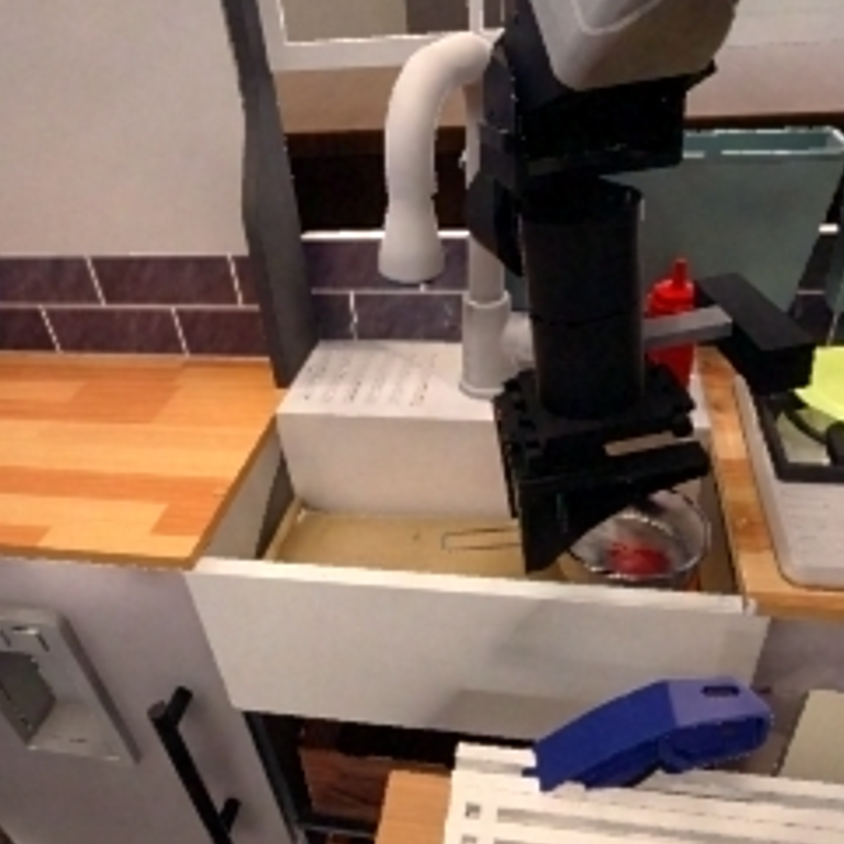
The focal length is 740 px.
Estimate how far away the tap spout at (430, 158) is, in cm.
37.3
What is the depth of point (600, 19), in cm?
24.7
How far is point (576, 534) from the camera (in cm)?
42.3
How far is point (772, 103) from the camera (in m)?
0.633
